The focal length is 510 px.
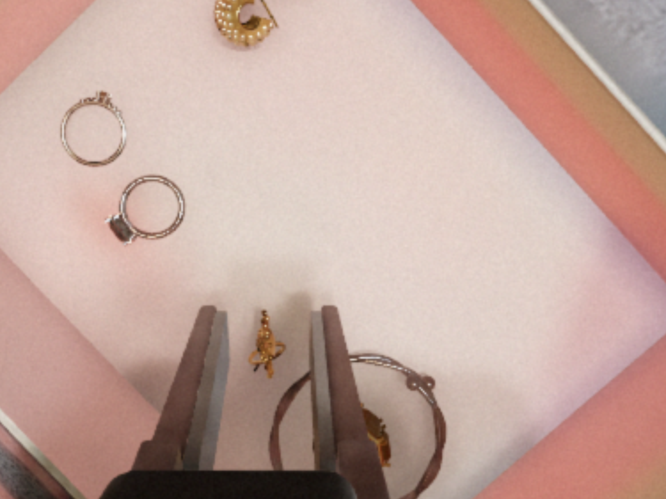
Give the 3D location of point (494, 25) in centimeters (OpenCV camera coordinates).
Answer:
(4.0, -5.6, 12.6)

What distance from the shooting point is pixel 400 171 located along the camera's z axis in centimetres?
15.9

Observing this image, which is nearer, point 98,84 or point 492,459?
point 98,84

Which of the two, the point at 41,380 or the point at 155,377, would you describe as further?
the point at 155,377

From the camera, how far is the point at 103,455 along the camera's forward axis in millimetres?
132

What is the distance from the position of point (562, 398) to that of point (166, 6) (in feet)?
0.574

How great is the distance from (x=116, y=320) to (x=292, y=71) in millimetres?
96

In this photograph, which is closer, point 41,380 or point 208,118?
point 41,380

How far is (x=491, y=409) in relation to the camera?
17.4cm

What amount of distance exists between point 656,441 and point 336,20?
5.71 inches

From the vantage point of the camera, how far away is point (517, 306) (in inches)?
6.64

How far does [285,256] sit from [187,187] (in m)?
0.038

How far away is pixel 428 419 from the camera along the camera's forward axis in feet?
0.567

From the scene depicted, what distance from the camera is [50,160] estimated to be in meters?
0.151

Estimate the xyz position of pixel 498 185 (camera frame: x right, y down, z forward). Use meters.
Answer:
(0.050, -0.020, 0.162)

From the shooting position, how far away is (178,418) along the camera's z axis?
0.346ft

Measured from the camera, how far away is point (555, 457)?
167mm

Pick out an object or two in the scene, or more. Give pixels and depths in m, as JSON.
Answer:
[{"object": "gold beaded earring", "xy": [226, 16], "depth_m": 0.134}, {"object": "gold starburst jewelry", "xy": [269, 348], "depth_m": 0.150}, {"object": "small silver ring", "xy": [100, 95], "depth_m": 0.145}]
